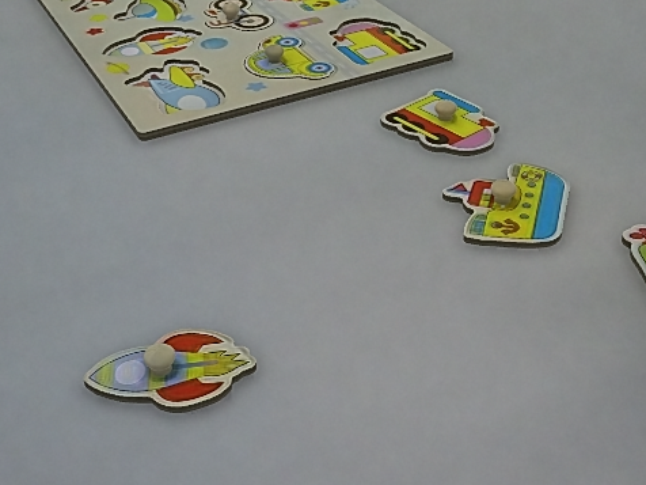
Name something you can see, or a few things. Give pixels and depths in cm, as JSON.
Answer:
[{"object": "wooden vehicle puzzle board", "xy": [135, 4], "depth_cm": 73.9}]

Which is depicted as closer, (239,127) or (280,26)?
(239,127)

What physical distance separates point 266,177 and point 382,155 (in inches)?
2.68

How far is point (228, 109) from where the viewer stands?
583 millimetres

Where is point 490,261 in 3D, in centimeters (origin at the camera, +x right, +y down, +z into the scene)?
(8.1, 0.9, 45.9)

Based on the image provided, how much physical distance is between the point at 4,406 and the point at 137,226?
0.133 metres

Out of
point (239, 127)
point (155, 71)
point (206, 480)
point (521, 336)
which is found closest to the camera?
point (206, 480)

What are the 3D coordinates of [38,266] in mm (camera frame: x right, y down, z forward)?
(-139, 12, 466)

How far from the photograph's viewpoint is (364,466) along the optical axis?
357 millimetres

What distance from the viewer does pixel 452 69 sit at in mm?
633

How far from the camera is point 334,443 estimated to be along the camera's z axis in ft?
1.203

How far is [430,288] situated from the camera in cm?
44.3

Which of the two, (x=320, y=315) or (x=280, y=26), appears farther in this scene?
(x=280, y=26)

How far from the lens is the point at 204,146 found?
55.9 centimetres

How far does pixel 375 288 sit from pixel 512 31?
0.314m

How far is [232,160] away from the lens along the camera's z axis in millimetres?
544

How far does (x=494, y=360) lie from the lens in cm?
40.2

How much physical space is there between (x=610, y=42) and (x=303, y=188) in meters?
0.278
